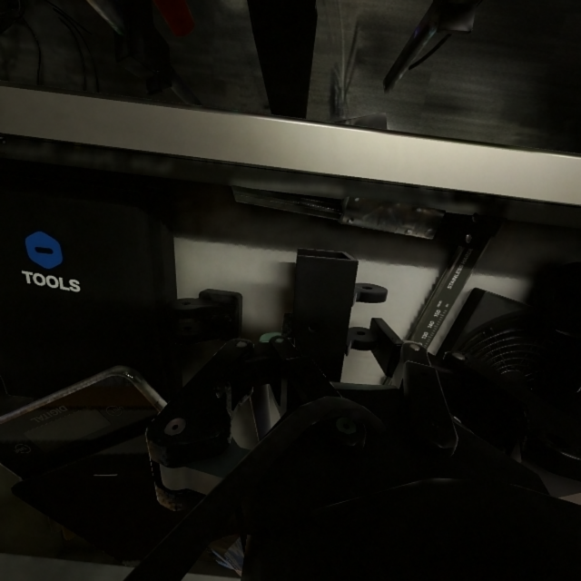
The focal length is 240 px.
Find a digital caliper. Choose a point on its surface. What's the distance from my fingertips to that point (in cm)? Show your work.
Where the fingertips would meet: pixel (330, 326), depth ≈ 16.9 cm
Digital caliper: pixel (453, 282), depth ≈ 17.4 cm
Ahead = object depth − fingertip depth = 17.4 − 16.9 = 0.5 cm
Right of the fingertips ≈ 9.1 cm
Down from the fingertips ≈ -3.1 cm
Distance = √(ahead² + right² + down²) = √(0.5² + 9.1² + (-3.1)²) = 9.6 cm
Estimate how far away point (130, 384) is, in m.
0.164
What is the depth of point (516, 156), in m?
0.090
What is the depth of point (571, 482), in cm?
6.8
